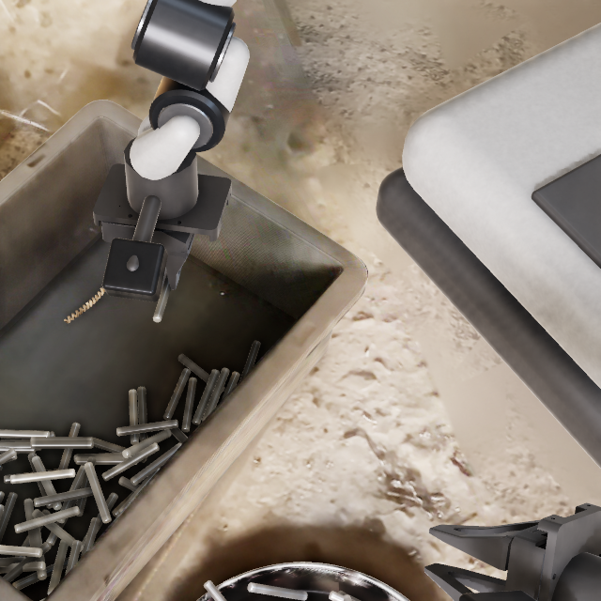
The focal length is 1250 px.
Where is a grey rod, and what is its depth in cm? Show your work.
Pixel: (155, 427)
Edges: (116, 432), (178, 423)
Size in pixels = √((178 − 116)² + (432 − 423)²) = 63 px
Actual size ≈ 5.4 cm
Distance from the camera = focal length × actual size / size in pixels = 1250 × 5.4 / 63 = 107.1 cm
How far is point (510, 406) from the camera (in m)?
1.147
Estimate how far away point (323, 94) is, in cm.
135.8
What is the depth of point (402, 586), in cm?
104.4
